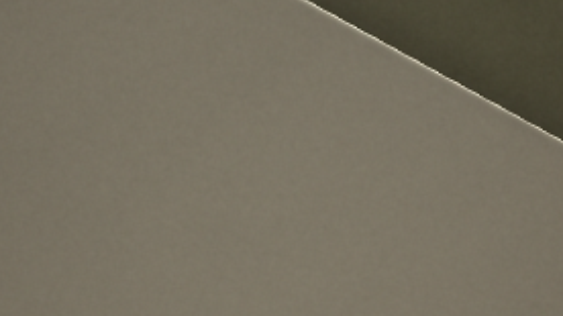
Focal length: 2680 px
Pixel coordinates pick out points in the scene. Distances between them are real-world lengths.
Q1. How far apart, point to point, are the spot at pixel [262, 37] and the spot at pixel [39, 143]? Round it. Tell me briefly.
A1. They're about 2 in apart.

Q2. Depth to the spot at pixel [382, 225], please. Round it. Tell me briefly.
A2. Maybe 23 in.

Q3. What's the camera depth reading for the spot at pixel [137, 86]? Round it. Tell me briefly.
A3. Roughly 24 in.

Q4. what is distance between the spot at pixel [19, 153] and the spot at pixel [382, 225]
Round it. Tell me briefly.
A4. 3 in or so.

Q5. Quick one: depth of the spot at pixel [404, 153]? Round it. Tell me briefly.
A5. 24 in.

